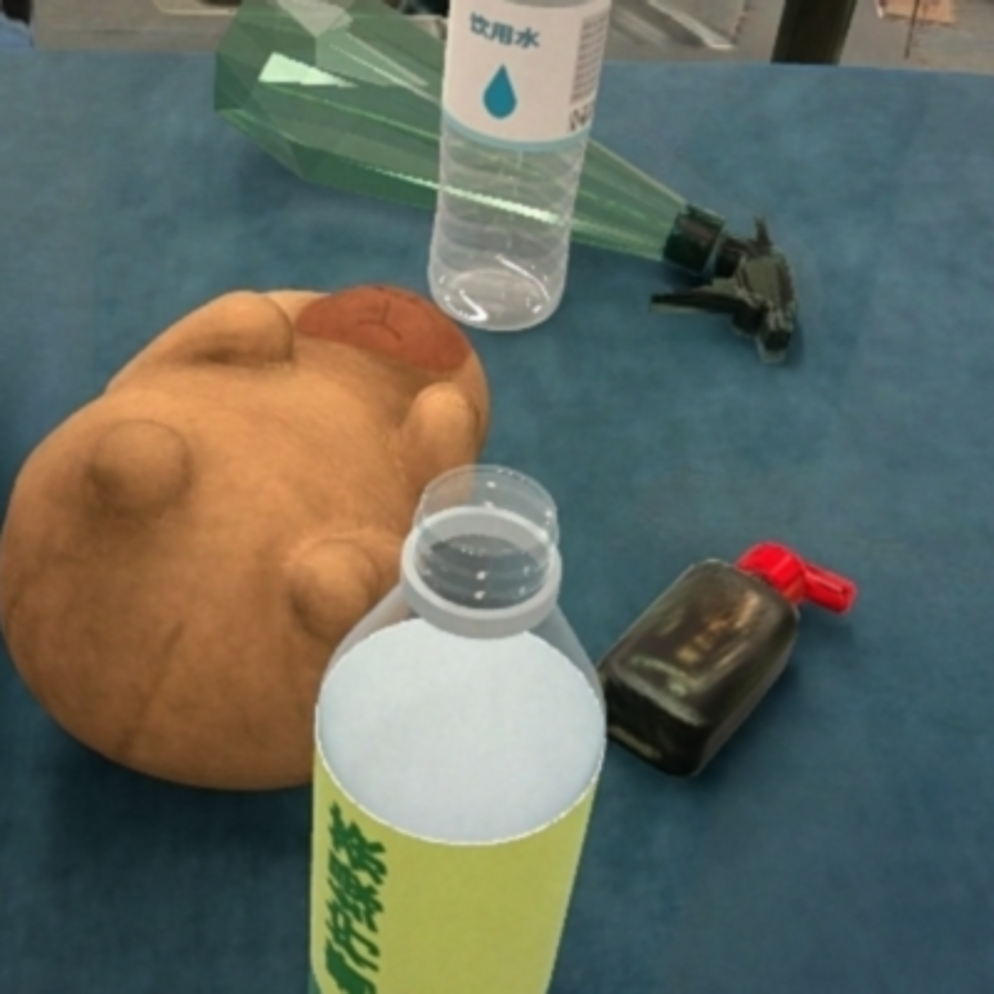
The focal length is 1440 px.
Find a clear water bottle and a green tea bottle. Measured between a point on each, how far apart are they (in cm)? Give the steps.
Clear water bottle: pixel (485, 254), depth ≈ 63.8 cm
Green tea bottle: pixel (468, 756), depth ≈ 27.2 cm
Gap across the image ≈ 15.7 cm
Depth gap = 63.8 - 27.2 = 36.6 cm
Distance = √(gap across the image² + depth gap²) = √(15.7² + 36.6²) = 39.8 cm
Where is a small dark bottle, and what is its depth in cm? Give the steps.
Location: (711, 632)
Edge pixels: (660, 596), (765, 692)
Size in pixels = √((765 - 660)² + (692 - 596)²) = 142 px
Actual size ≈ 4.9 cm
Distance = focal length · actual size / size in pixels = 1440 · 4.9 / 142 = 49.7 cm
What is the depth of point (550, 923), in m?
0.32
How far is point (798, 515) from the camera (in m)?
0.59
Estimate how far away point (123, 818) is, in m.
0.46
